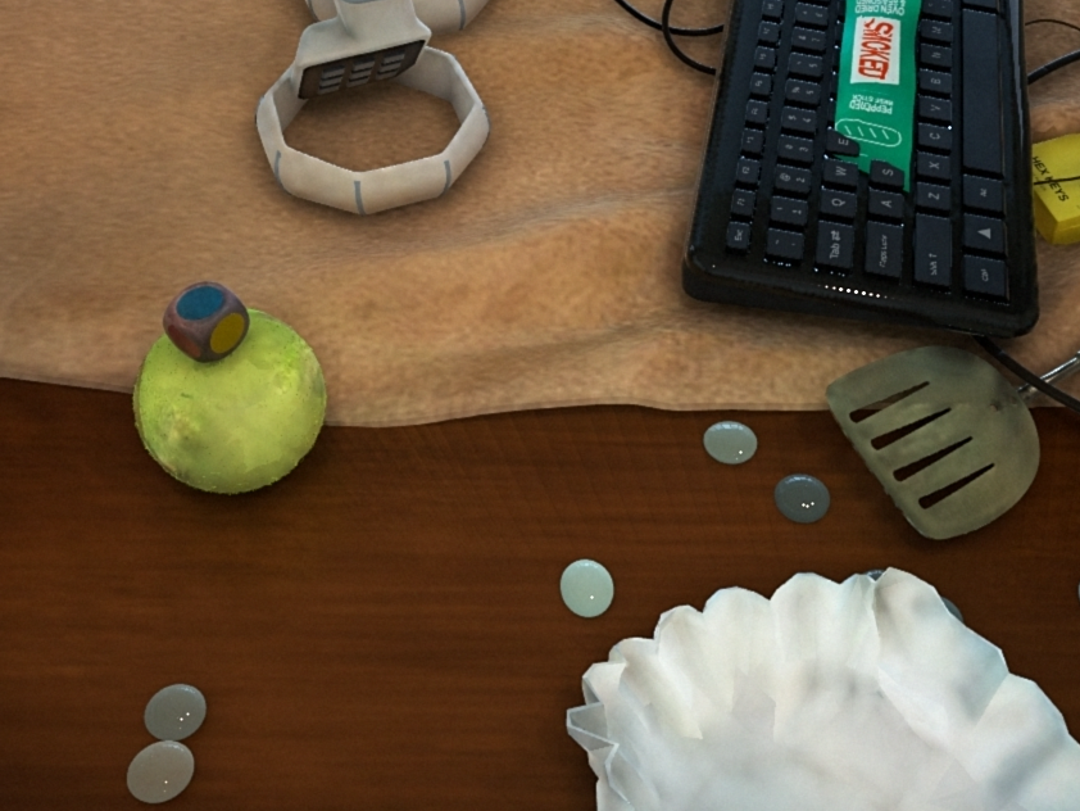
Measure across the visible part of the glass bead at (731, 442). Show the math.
Physical size ≈ 2.0 cm
Edge pixels: (704, 438), (756, 446)
Apparent size = √((756 - 704)² + (446 - 438)²) = 53 px
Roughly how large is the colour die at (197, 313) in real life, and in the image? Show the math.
Physical size ≈ 2.5 cm
Edge pixels: (178, 293), (234, 350)
Apparent size = √((234 - 178)² + (350 - 293)²) = 80 px
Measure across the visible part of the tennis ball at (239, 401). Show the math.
Physical size ≈ 6.3 cm
Edge pixels: (139, 435), (323, 374)
Apparent size = √((323 - 139)² + (435 - 374)²) = 194 px
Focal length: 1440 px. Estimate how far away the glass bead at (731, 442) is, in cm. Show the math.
Distance from the camera = focal length × physical size / apparent size = 1440 × 2.0 / 53 = 54.3 cm
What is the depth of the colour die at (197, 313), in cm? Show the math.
Distance from the camera = focal length × physical size / apparent size = 1440 × 2.5 / 80 = 45.0 cm
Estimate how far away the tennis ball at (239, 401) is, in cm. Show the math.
Distance from the camera = focal length × physical size / apparent size = 1440 × 6.3 / 194 = 46.8 cm
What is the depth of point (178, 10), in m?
0.67
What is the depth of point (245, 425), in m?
0.47
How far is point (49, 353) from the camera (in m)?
0.54
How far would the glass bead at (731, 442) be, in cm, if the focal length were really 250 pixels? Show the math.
Distance from the camera = focal length × physical size / apparent size = 250 × 2.0 / 53 = 9.4 cm
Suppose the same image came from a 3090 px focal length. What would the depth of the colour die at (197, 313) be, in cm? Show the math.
Distance from the camera = focal length × physical size / apparent size = 3090 × 2.5 / 80 = 96.6 cm
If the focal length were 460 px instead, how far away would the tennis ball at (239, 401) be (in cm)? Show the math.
Distance from the camera = focal length × physical size / apparent size = 460 × 6.3 / 194 = 14.9 cm
